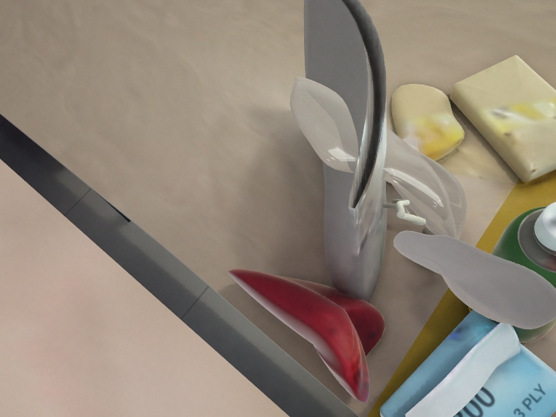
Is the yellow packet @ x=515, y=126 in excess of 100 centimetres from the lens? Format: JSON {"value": false}
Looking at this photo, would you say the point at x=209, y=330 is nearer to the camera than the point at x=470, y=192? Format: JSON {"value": false}
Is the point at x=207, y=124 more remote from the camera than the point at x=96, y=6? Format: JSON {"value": false}
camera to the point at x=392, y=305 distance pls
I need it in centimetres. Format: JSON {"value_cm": 48.6}
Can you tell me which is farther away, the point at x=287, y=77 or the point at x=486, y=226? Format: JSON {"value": "point at x=287, y=77"}
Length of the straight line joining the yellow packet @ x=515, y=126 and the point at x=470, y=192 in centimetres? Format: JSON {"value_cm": 8.5}
